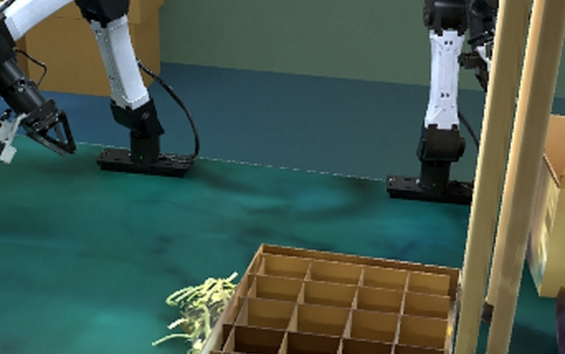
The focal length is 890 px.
From the cardboard compartment grid at pixel [331, 301], how far is pixel [10, 68]? Report lengths in feet. Answer in a sentence. Answer: In the real scene, the cardboard compartment grid at pixel [331, 301] and pixel [10, 68] are separated by 2.3ft, point to point.
From pixel [438, 86], how far is pixel [164, 157]? Report lengths in feet. Answer in a sentence. Answer: In the real scene, pixel [438, 86] and pixel [164, 157] are separated by 2.0ft, point to point.
From pixel [445, 331], how far is pixel [101, 14]? Report lengths in feet. Answer in a sentence. Answer: In the real scene, pixel [445, 331] and pixel [101, 14] are separated by 2.9ft, point to point.
From pixel [200, 321], how far is pixel [251, 290]? Report lengths in feet. Answer in a sentence. Answer: In the real scene, pixel [200, 321] and pixel [251, 290] are separated by 0.3ft, point to point.
Estimate the distance between the camera and the cardboard compartment grid at pixel [331, 301]. Report lengths in feet. Answer in a sentence. Answer: Looking through the camera, the cardboard compartment grid at pixel [331, 301] is about 4.7ft away.
Determine whether pixel [101, 14] is positioned farther from the camera than pixel [200, 321]. (Y/N) Answer: Y.
Between pixel [251, 290] and pixel [164, 157], which is further from where the shot was taken? Answer in a sentence. Answer: Of pixel [164, 157] and pixel [251, 290], the more distant from the viewpoint is pixel [164, 157].
Which is farther out, pixel [10, 68] or pixel [445, 331]? Answer in a sentence. Answer: From the camera's viewpoint, the farther of pixel [10, 68] and pixel [445, 331] is pixel [10, 68].
